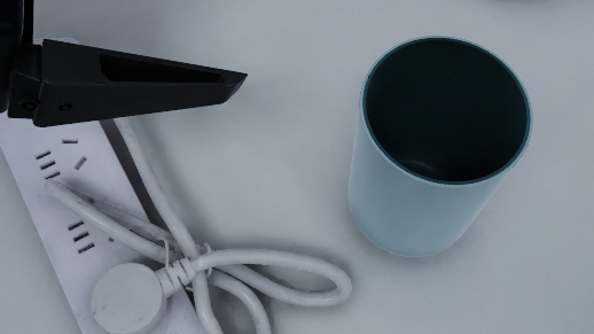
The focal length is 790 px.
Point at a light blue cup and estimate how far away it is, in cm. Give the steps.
Location: (407, 196)
Endpoints: (360, 91), (493, 193)
Apparent size = √((493 - 360)² + (193 - 91)²) = 168 px
Physical size ≈ 6.9 cm
Distance from the camera = focal length × physical size / apparent size = 790 × 6.9 / 168 = 32.4 cm
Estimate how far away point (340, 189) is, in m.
0.420
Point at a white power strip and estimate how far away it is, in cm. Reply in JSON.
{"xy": [67, 165], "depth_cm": 38.8}
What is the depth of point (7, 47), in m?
0.234
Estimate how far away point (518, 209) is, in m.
0.418
